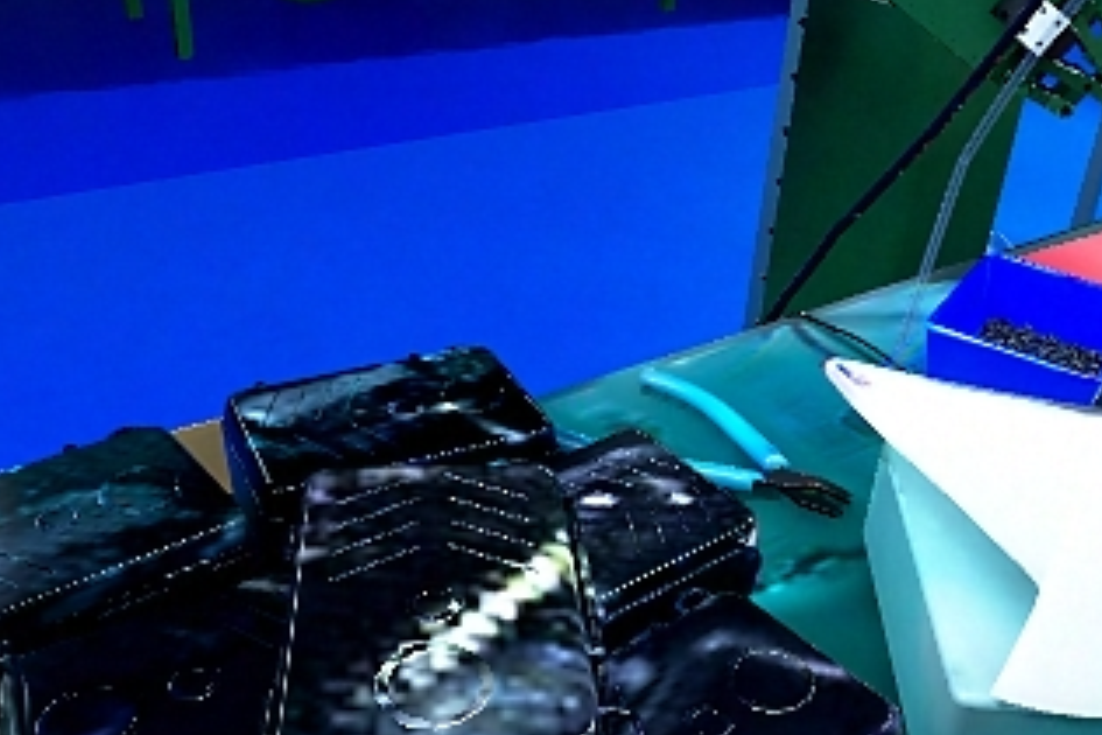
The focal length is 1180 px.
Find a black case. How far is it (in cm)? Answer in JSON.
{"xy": [463, 568], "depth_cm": 32.6}
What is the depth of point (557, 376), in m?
2.038
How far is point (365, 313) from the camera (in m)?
2.165
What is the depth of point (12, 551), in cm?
38.9
